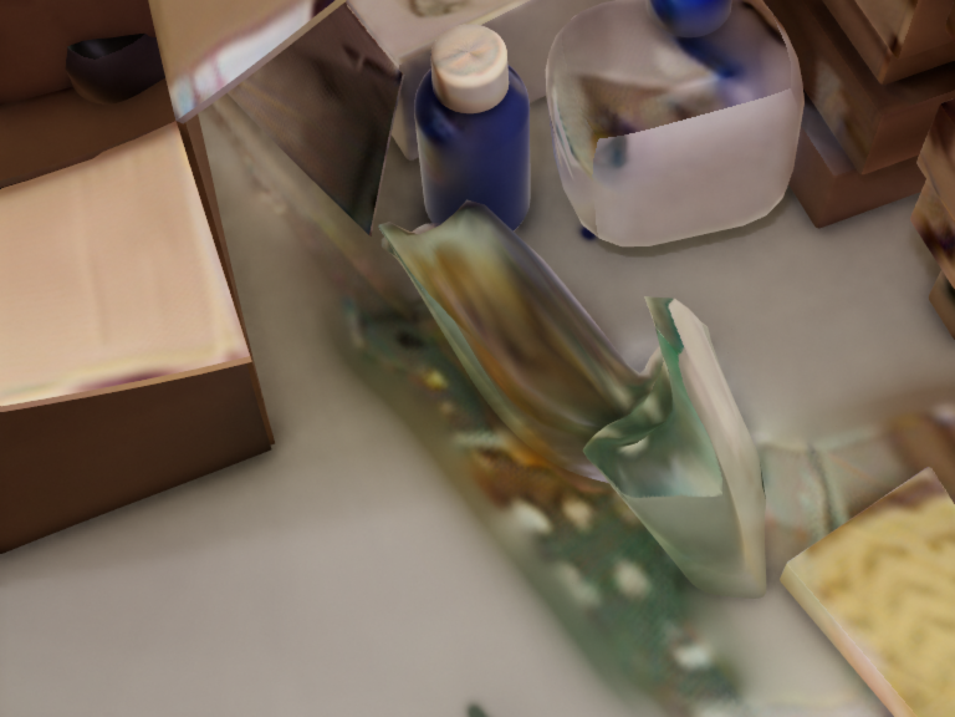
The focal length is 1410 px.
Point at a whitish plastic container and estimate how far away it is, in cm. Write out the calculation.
Location: (650, 95)
Edge pixels: (549, 123), (800, 123)
Size in pixels = 800 − 549 = 251 px
True size ≈ 12.8 cm
Depth = focal length × true size / size in pixels = 1410 × 12.8 / 251 = 71.9 cm
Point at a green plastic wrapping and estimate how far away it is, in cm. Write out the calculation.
Location: (680, 456)
Edge pixels: (426, 224), (765, 509)
Size in pixels = √((765 − 426)² + (509 − 224)²) = 443 px
True size ≈ 22.9 cm
Depth = focal length × true size / size in pixels = 1410 × 22.9 / 443 = 72.9 cm
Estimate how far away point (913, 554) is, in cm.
68.9
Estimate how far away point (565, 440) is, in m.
0.73
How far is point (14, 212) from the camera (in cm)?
47.0
